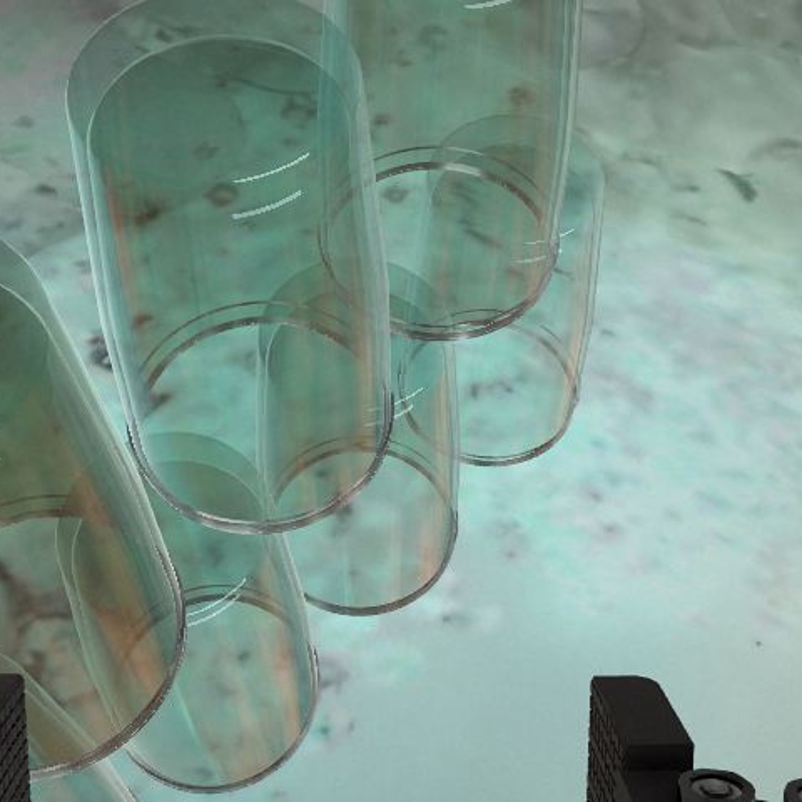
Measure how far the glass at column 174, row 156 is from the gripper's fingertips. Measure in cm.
10.0 cm
